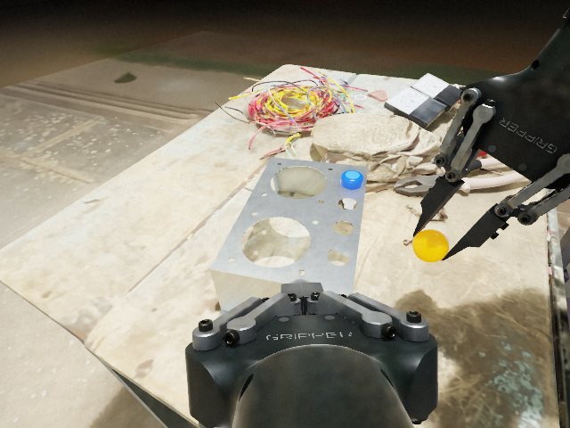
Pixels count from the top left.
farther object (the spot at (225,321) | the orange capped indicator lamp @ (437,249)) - the orange capped indicator lamp @ (437,249)
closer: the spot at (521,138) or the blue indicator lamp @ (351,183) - the spot at (521,138)
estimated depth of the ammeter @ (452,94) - 634 millimetres
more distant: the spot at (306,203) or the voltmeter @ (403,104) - the voltmeter @ (403,104)
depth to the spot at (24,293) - 367 millimetres
